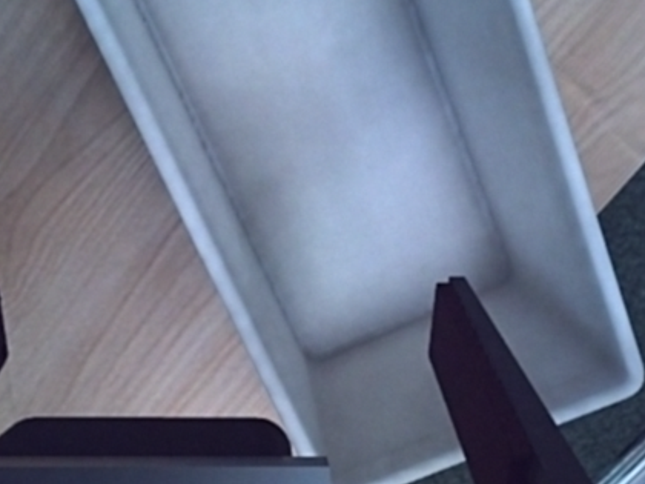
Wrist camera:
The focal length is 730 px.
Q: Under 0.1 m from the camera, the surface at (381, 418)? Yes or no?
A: no
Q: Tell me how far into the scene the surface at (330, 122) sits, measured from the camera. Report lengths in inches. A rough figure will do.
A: The camera is 11 in from the surface at (330, 122).
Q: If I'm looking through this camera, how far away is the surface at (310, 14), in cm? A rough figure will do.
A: Its depth is about 27 cm.
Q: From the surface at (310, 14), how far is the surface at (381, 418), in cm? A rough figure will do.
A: Around 14 cm.
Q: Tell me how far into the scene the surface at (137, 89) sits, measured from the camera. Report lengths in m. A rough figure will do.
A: Looks like 0.18 m.
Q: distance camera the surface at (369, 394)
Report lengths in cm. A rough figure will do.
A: Around 27 cm.
